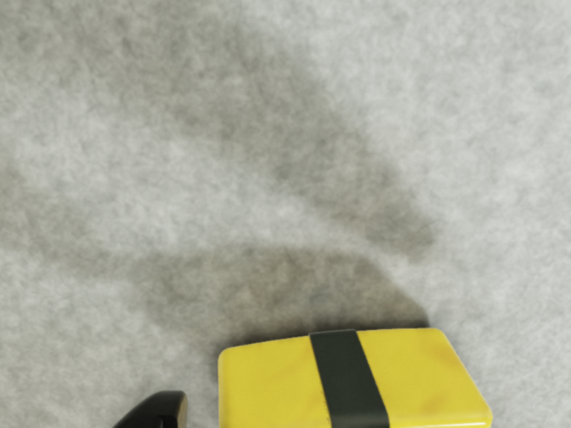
**Estimate the distance from the camera to point (x=126, y=249).
1: 12 cm 2: 8 cm**
2

**Point (x=24, y=117) is how far from the camera?
1: 8 cm 2: 13 cm**
1

**am i right that point (x=500, y=402) is further from camera than point (x=453, y=426)
1: Yes 2: No**
1

**Camera distance of point (x=115, y=161)?
1: 13 cm 2: 5 cm 3: 8 cm 4: 3 cm**
3

